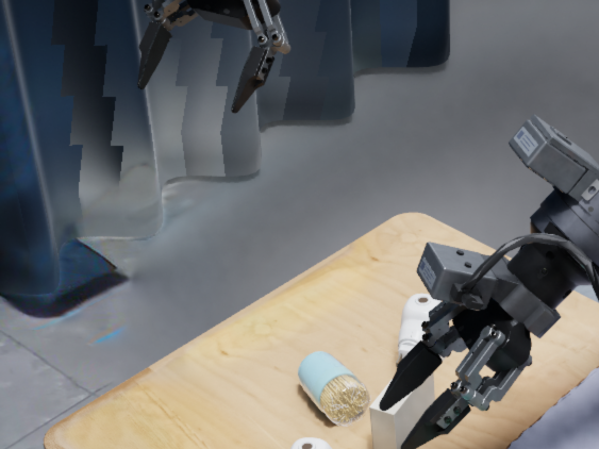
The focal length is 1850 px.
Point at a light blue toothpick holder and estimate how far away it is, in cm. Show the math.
Pixel: (319, 367)
Opposite edges: (301, 385), (333, 356)
Apparent size = √((333 - 301)² + (385 - 356)²) = 43 px
True size ≈ 3.8 cm
Distance from the camera = focal length × true size / apparent size = 1850 × 3.8 / 43 = 163.5 cm
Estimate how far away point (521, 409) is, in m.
1.601
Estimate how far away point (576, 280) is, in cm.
134.6
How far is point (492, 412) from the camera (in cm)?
160.0
